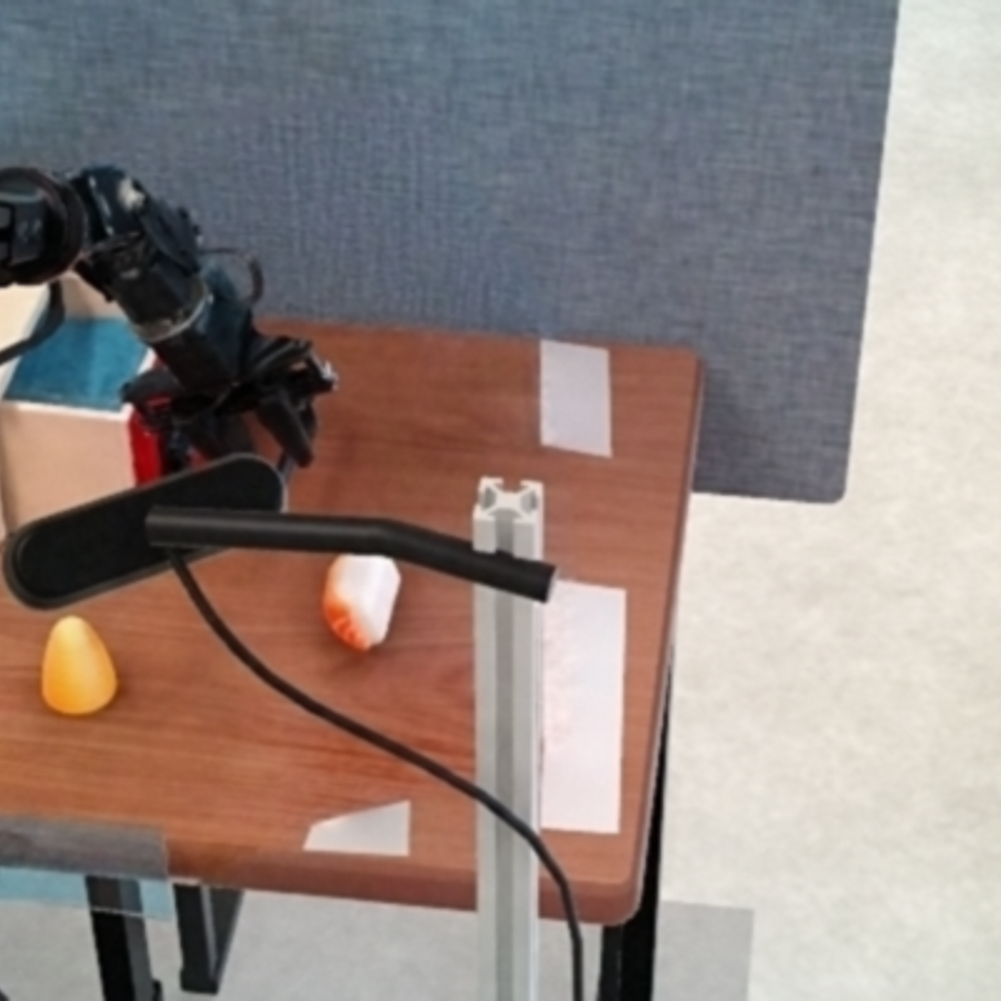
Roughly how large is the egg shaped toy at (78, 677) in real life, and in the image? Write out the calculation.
Physical size ≈ 4.7 cm
Edge pixels: (78, 618), (78, 713)
Size in pixels = 713 − 618 = 95 px
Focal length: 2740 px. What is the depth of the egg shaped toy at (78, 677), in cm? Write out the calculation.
Distance from the camera = focal length × physical size / size in pixels = 2740 × 4.7 / 95 = 135.6 cm
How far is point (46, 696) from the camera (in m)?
1.300
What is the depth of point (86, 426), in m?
1.333
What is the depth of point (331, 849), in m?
1.237
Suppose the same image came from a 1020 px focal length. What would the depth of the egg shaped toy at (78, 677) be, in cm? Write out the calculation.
Distance from the camera = focal length × physical size / size in pixels = 1020 × 4.7 / 95 = 50.5 cm
